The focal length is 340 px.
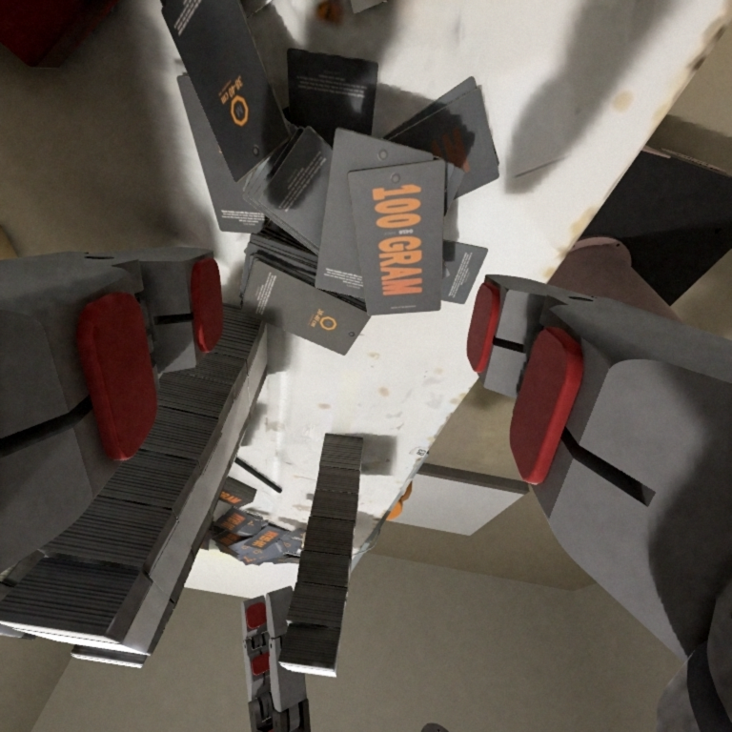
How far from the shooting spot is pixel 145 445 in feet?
0.68

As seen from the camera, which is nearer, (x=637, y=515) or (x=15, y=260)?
(x=637, y=515)

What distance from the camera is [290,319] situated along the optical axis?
0.26 metres

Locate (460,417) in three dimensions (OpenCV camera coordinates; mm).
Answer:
(442, 242, 1564)

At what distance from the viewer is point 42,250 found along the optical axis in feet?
0.95

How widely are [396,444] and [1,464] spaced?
1.366 ft

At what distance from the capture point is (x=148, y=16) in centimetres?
18.1

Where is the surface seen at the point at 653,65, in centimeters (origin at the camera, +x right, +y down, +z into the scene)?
(14.9, -15.6, 17.5)

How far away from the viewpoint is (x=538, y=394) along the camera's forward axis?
0.224 ft

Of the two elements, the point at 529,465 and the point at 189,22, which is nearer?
the point at 529,465

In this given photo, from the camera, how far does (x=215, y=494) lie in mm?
267

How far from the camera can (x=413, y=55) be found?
0.594 feet

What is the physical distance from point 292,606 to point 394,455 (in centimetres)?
20.9

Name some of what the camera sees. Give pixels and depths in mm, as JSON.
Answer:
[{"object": "dark grey card", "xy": [404, 273], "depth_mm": 209}]

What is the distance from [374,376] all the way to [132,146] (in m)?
0.26

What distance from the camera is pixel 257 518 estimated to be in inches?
26.05

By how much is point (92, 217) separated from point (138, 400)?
285 millimetres

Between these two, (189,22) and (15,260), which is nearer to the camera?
(15,260)
